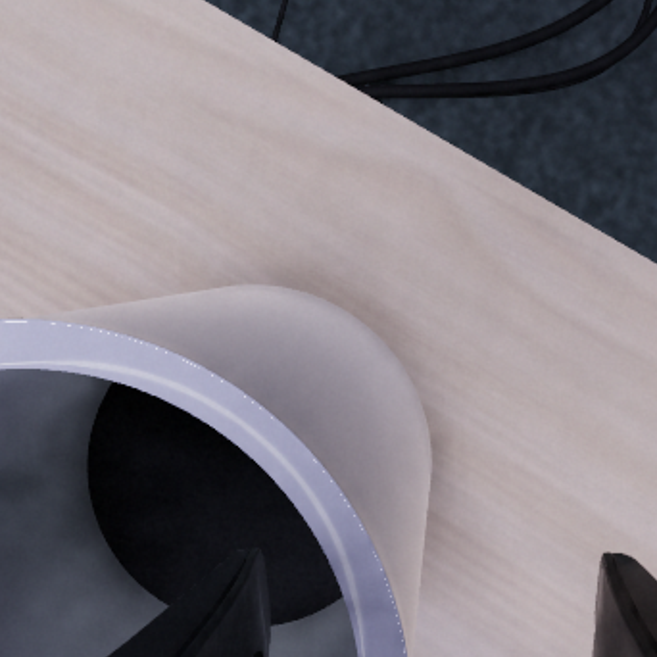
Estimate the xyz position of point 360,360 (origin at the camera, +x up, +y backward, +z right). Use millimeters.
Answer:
(-6, -140, 7)

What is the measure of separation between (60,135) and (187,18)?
0.133 ft

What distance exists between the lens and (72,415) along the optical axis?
16.7 centimetres

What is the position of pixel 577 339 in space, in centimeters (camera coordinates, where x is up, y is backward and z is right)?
(-0.2, -16.8, 5.8)

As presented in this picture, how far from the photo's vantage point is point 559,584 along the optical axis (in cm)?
17.5

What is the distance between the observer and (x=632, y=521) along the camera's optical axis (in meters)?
0.170

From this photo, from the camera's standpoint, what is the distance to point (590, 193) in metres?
0.737

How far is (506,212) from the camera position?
16.8cm

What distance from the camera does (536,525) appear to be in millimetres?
174

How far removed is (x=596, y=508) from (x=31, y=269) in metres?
0.144

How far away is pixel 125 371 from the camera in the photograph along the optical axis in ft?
0.284

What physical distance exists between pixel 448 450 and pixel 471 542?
0.075 ft

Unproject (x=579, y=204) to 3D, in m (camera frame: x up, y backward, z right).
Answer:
(0.128, -0.740, 0.261)

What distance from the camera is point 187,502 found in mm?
178

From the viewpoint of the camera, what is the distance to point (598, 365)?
0.550ft

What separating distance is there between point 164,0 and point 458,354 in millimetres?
106
